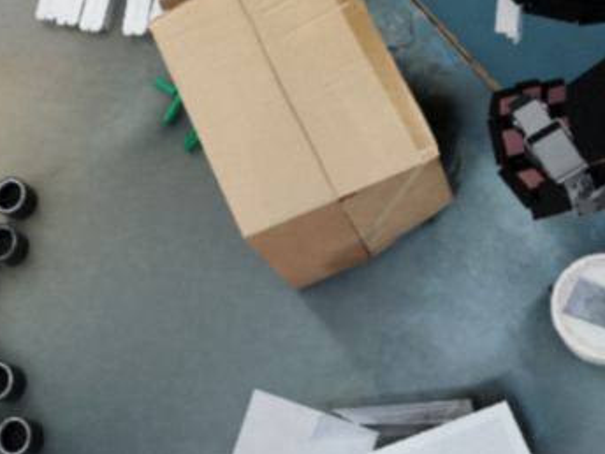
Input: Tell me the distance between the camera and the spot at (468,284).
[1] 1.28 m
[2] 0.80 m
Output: [1]
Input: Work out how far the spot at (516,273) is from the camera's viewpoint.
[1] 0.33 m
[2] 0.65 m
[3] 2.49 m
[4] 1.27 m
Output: [4]
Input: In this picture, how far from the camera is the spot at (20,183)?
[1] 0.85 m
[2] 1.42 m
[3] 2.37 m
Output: [2]
